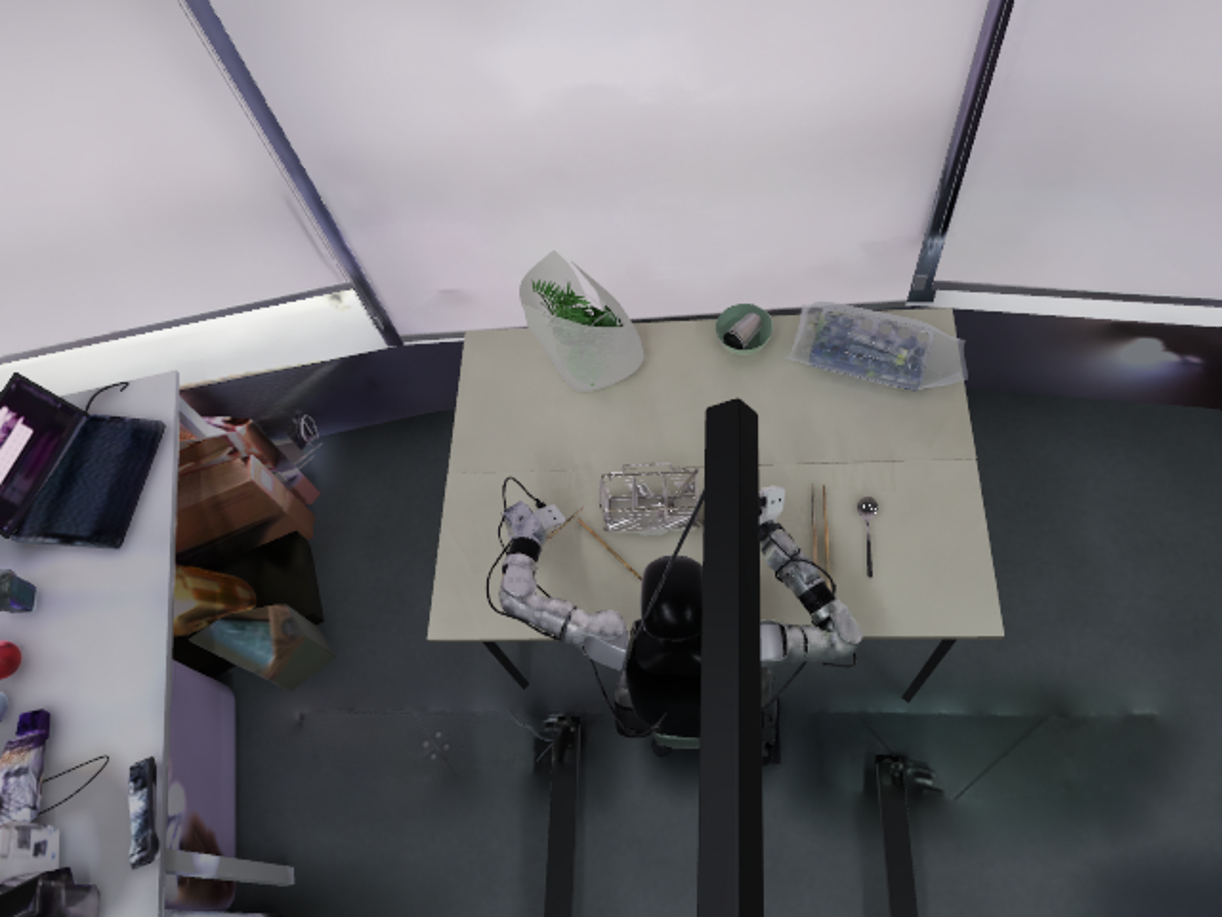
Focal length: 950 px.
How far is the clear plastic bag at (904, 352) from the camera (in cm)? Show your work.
True size ≈ 38.8 cm
Edge pixels: (798, 326), (966, 368)
Size in the image = √((966 − 798)² + (368 − 326)²) = 173 px
Distance from the camera = focal length × true size ÷ size in the image = 950 × 38.8 ÷ 173 = 213.1 cm
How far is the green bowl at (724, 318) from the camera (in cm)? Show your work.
True size ≈ 13.4 cm
Edge pixels: (716, 329), (773, 329)
Size in the image = 773 − 716 = 57 px
Distance from the camera = focal length × true size ÷ size in the image = 950 × 13.4 ÷ 57 = 223.3 cm
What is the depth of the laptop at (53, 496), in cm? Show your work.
True size ≈ 35.9 cm
Edge pixels: (38, 544), (82, 410)
Size in the image = √((82 − 38)² + (544 − 410)²) = 141 px
Distance from the camera = focal length × true size ÷ size in the image = 950 × 35.9 ÷ 141 = 241.9 cm
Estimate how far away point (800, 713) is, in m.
2.63
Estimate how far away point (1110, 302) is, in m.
2.62
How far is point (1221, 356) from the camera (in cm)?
265.9
